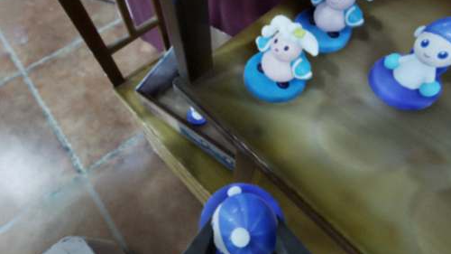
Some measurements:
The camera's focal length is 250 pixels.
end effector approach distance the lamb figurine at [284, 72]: 0.082 m.
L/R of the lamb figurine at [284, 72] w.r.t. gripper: Right.
